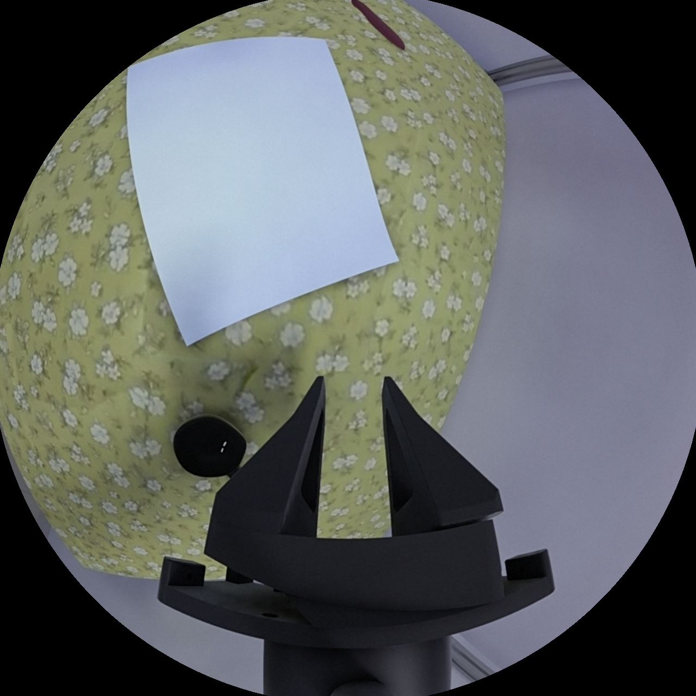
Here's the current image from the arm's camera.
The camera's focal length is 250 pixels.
Report the depth difference of the black rounded container at (214,443) with respect to the spot at pixel (242,185). -> approx. 4.8 centimetres
How far back from the lens is the spot at pixel (482,556)? -> approx. 3.5 centimetres
how far the spot at pixel (312,392) from the black rounded container at (214,443) -> approx. 17.0 centimetres
I'm checking: the spot at pixel (428,447) further than 2.9 centimetres from the camera? -> yep
